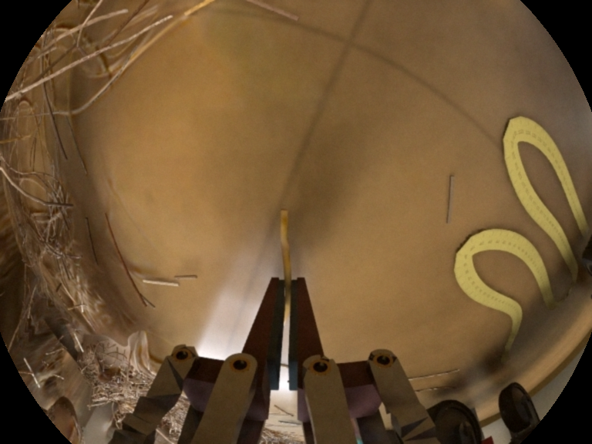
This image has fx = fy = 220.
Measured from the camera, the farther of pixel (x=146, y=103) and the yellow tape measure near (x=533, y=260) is the yellow tape measure near (x=533, y=260).
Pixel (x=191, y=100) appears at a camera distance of 102 mm.
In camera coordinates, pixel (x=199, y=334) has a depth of 188 mm.
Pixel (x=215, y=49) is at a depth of 89 mm.
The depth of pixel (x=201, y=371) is 50 mm.
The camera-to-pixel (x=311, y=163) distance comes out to 114 mm.
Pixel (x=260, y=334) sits 71 mm from the camera.
